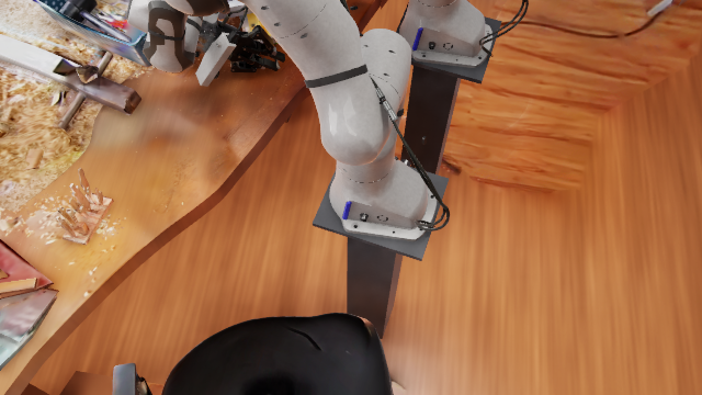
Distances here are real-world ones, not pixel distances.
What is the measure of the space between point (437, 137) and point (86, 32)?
942 millimetres

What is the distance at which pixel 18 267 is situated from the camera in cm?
130.2

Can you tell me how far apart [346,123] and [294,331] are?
673 millimetres

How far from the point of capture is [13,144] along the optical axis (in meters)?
1.452

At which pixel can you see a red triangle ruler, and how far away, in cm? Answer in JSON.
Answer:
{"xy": [24, 272], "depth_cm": 129.6}

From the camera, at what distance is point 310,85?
39.72 inches

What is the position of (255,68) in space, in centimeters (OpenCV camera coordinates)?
(-22.2, -29.9, 152.3)

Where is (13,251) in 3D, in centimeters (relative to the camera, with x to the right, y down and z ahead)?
(-67.7, 10.9, 131.9)

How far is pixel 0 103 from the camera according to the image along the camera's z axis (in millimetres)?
1495

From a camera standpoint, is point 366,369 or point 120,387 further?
point 366,369

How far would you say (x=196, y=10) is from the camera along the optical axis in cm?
92.4

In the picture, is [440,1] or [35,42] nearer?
[440,1]

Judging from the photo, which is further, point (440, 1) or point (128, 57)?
point (128, 57)

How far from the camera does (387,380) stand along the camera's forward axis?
1456 mm

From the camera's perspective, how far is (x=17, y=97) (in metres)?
1.498

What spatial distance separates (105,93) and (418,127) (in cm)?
82.7

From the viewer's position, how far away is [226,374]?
144.4 centimetres

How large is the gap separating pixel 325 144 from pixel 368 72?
0.133 metres
